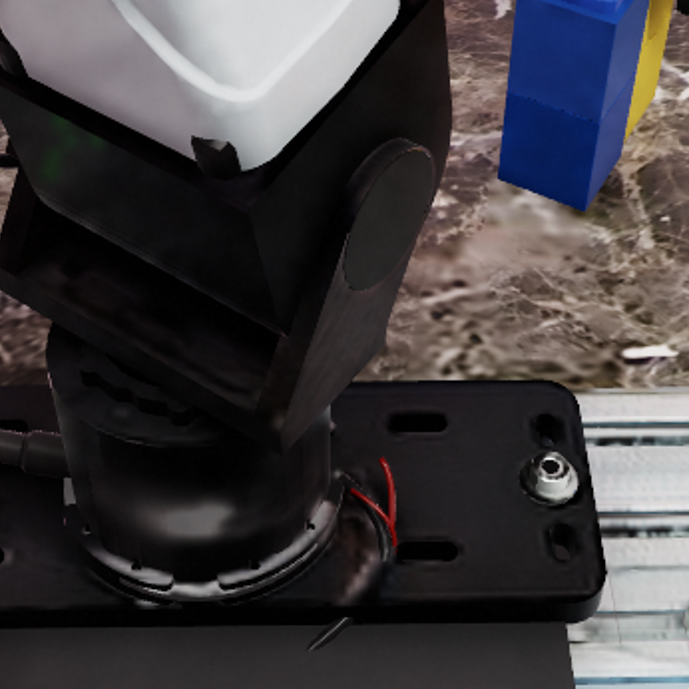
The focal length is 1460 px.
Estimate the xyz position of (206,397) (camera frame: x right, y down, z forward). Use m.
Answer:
(-0.029, 0.011, 0.310)

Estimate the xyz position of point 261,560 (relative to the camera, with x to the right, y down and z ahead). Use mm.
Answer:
(-20, 52, 358)

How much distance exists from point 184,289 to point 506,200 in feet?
0.59

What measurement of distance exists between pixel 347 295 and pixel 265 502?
0.219 feet

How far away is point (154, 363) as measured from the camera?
0.32m

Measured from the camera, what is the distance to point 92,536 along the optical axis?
362mm

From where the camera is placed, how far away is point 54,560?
0.37 metres

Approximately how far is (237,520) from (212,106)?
0.12 m

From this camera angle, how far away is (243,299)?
0.954 ft

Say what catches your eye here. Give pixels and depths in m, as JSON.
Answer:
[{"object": "blue toy brick", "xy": [574, 30], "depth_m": 0.427}]

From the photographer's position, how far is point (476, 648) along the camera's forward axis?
0.36 meters

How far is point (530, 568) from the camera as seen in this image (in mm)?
367

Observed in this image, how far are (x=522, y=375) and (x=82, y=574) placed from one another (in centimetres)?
14.3

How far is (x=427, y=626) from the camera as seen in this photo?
0.37 m

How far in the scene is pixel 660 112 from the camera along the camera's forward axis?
50.9cm

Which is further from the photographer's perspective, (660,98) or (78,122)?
(660,98)

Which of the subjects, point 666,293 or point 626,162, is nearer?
point 666,293
